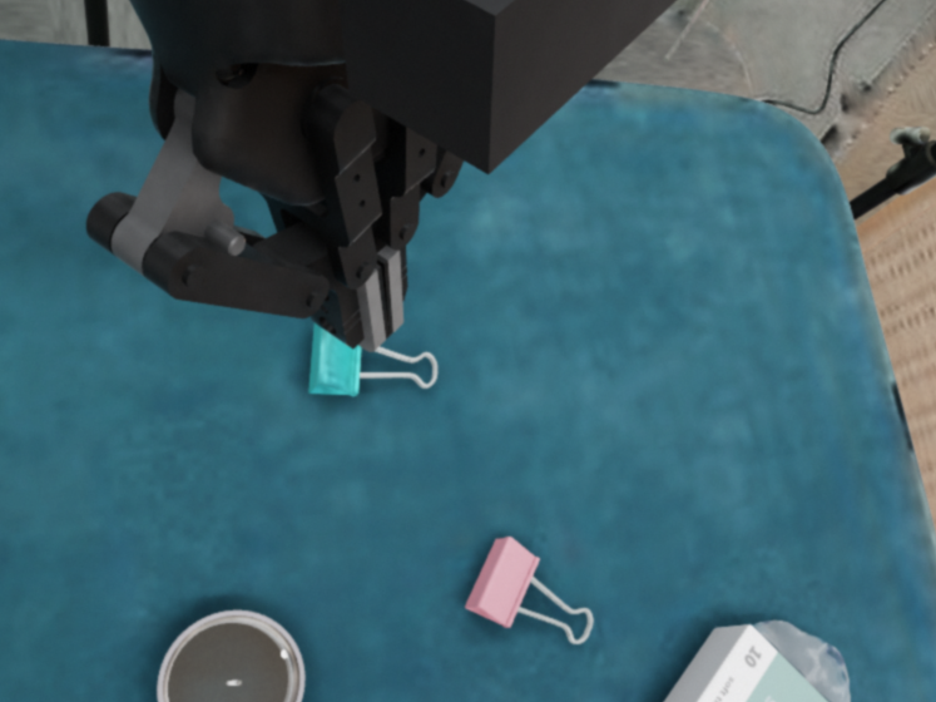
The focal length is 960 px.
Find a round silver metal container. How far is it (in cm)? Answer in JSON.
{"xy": [212, 668], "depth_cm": 35.5}
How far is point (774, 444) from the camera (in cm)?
47.8
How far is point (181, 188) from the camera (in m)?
0.19
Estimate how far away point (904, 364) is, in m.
1.11
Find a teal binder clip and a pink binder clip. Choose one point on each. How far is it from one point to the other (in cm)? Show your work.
Teal binder clip: pixel (338, 365), depth ≈ 40.0 cm
Pink binder clip: pixel (513, 583), depth ≈ 40.2 cm
Offset across the image ≈ 11.6 cm
Depth offset = 40.2 - 40.0 = 0.2 cm
Straight-line distance = √(offset across the image² + depth offset²) = √(11.6² + 0.2²) = 11.6 cm
